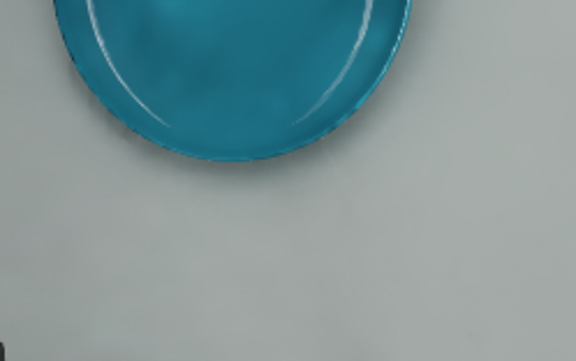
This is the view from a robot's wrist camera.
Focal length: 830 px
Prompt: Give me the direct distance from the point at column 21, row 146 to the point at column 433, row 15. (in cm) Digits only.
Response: 12.8

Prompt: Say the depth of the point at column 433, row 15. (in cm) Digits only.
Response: 22.6

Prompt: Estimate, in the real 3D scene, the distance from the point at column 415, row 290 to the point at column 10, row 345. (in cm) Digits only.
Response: 13.0

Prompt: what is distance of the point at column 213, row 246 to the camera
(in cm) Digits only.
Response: 24.8

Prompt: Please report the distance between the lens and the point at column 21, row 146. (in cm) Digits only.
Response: 25.5

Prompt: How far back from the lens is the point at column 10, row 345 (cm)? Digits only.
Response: 26.5

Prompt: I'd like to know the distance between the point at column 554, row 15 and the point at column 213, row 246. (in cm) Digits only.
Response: 11.6

